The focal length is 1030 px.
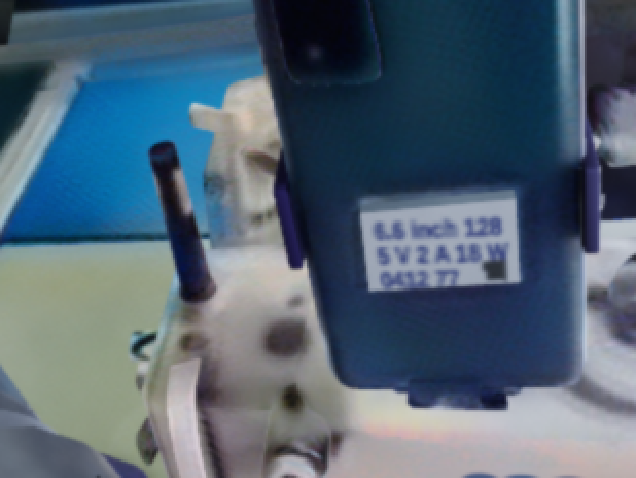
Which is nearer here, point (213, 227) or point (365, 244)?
point (365, 244)

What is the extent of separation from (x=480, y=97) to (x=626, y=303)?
0.146 m

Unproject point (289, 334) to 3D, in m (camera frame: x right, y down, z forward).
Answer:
(-0.011, 0.036, 0.395)

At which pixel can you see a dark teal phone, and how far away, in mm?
(427,29), 249 mm

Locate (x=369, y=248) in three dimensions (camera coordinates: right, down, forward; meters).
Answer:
(0.014, 0.002, 0.288)

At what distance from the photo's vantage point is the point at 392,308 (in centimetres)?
30.6

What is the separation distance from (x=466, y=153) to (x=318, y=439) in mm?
131

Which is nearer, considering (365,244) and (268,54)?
(268,54)

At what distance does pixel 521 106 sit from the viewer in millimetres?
261

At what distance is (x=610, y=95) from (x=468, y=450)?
0.158 m

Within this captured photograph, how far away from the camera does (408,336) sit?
31.2 cm

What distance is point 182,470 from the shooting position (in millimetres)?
355

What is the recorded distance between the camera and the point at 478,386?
319 mm

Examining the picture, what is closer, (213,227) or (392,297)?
(392,297)

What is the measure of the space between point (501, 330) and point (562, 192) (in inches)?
2.02

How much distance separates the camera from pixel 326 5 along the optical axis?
243mm

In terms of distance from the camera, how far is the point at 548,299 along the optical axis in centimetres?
29.9

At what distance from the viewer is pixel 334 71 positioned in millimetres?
253
